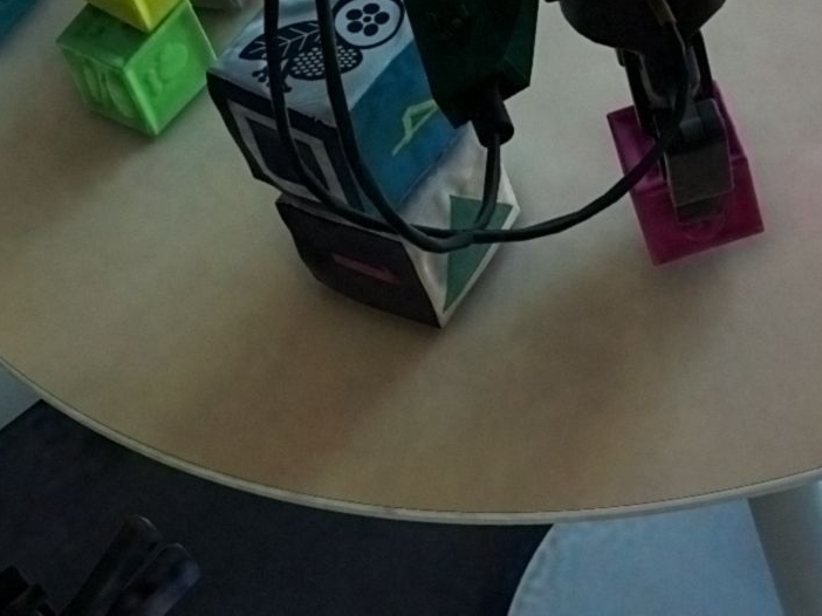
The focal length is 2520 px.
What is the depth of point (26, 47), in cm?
142.7
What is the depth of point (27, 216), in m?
1.345
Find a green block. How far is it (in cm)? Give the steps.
Pixel: (135, 94)
Endpoints: (79, 89), (203, 30)
Size in pixels = √((203 - 79)² + (89 - 30)²) = 137 px
Real size ≈ 7.7 cm
Depth = focal length × real size / size in pixels = 2520 × 7.7 / 137 = 141.6 cm
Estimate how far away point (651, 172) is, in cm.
115.1
